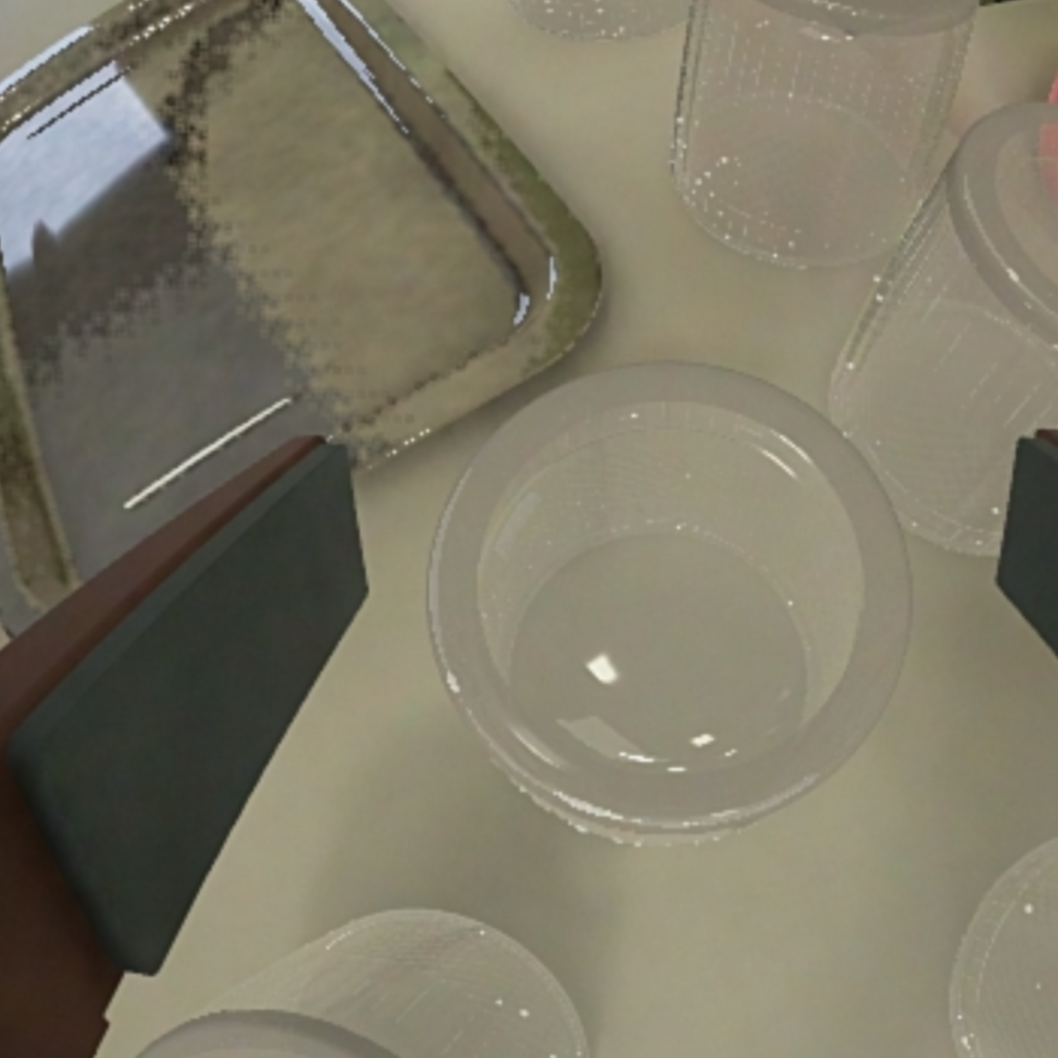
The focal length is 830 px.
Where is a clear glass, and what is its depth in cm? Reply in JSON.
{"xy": [666, 554], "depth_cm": 11.6}
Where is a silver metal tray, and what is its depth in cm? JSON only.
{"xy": [258, 188], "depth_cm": 23.9}
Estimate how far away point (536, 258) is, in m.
0.218
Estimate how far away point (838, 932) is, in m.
0.188
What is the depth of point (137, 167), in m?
0.246
